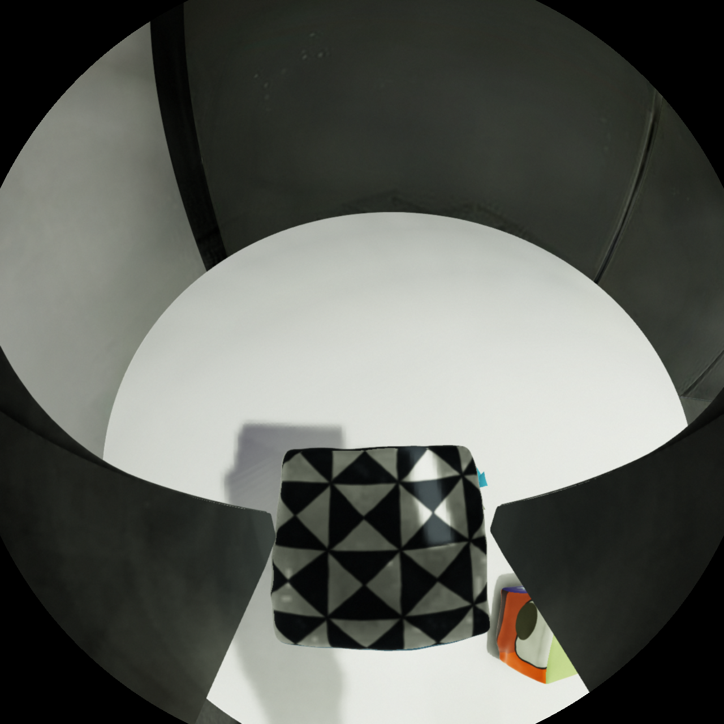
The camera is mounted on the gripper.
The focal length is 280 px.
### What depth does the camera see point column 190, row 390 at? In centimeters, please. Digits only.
30.6

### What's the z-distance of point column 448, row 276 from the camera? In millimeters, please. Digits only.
455

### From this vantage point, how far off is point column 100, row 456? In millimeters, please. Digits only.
486

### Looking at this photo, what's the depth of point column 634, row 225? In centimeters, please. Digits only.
52.1

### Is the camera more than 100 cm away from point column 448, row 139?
no

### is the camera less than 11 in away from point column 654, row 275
no

